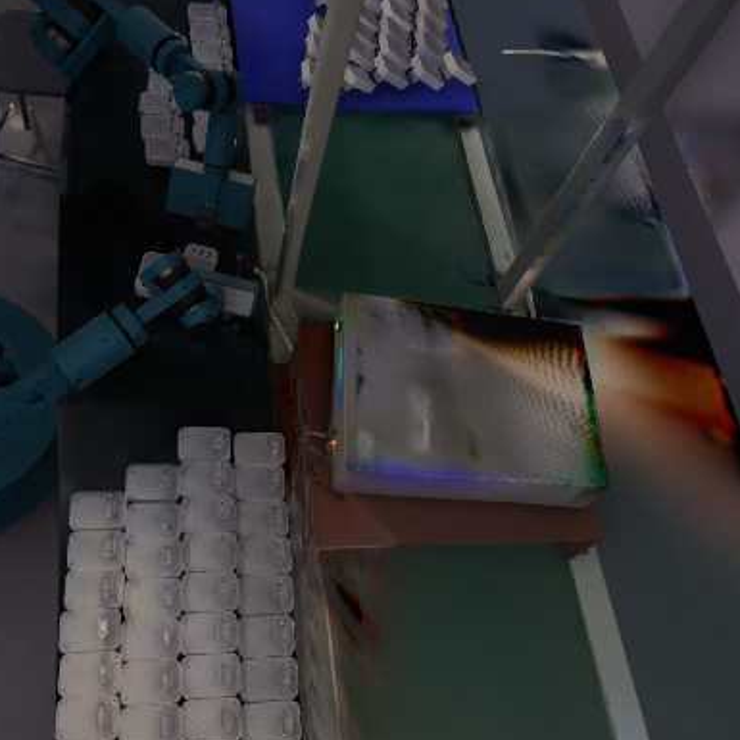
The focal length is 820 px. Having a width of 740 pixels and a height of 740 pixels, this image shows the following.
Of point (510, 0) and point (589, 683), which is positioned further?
point (510, 0)

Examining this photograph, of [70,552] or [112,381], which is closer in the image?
[70,552]

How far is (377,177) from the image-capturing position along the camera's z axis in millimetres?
1738

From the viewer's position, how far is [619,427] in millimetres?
1564

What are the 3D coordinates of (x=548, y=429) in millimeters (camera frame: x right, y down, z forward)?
(269, 90, 1251)

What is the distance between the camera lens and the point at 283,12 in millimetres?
1897

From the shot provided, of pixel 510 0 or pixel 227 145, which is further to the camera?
pixel 510 0

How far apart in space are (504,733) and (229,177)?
0.99 metres

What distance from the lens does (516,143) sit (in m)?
1.88

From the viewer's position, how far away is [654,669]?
134.9cm

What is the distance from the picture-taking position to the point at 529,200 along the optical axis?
70.83 inches

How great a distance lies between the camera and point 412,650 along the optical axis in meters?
1.27

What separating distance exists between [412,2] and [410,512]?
132.5cm

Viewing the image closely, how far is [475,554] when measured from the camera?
1.38 metres

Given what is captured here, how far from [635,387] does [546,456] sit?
0.48m

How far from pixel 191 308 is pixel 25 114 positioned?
1697mm

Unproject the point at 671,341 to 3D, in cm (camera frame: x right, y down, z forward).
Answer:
(61.2, -5.9, 169.7)
